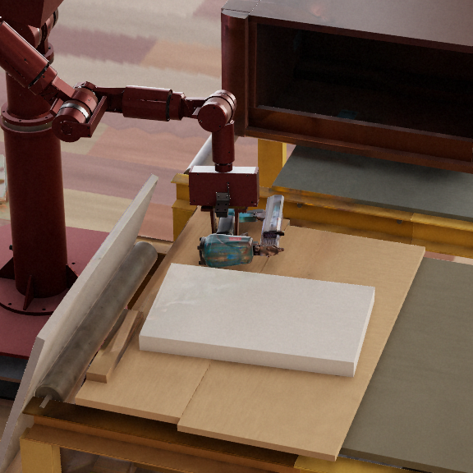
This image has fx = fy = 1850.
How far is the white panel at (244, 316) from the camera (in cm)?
364.0
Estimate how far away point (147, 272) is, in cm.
392.4
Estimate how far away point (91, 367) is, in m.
3.521
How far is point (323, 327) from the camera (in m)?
3.579
